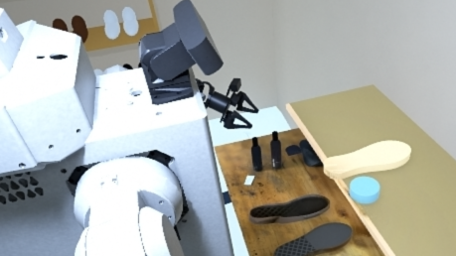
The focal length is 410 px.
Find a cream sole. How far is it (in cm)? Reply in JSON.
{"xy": [390, 157], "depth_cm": 113.9}
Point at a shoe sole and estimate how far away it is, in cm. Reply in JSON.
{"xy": [328, 234], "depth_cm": 130.1}
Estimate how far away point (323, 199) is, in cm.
141.5
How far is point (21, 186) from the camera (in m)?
0.561
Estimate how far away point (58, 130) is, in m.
0.507
